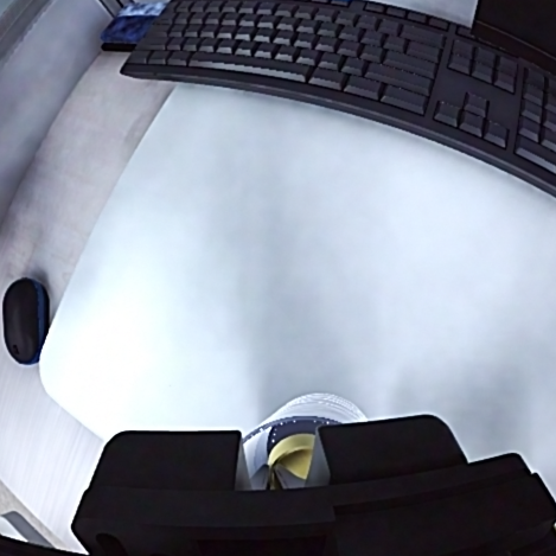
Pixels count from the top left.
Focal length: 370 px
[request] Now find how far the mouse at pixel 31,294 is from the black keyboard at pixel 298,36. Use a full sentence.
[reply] The distance from the black keyboard at pixel 298,36 to the mouse at pixel 31,294 is 13.8 inches.
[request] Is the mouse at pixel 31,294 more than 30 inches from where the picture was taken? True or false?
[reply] False.
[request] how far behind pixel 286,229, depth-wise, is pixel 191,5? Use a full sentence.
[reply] In this image, pixel 191,5 is behind pixel 286,229 by roughly 1.8 inches.
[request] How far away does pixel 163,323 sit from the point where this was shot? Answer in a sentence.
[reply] The distance between the camera and pixel 163,323 comes out to 10.1 inches.
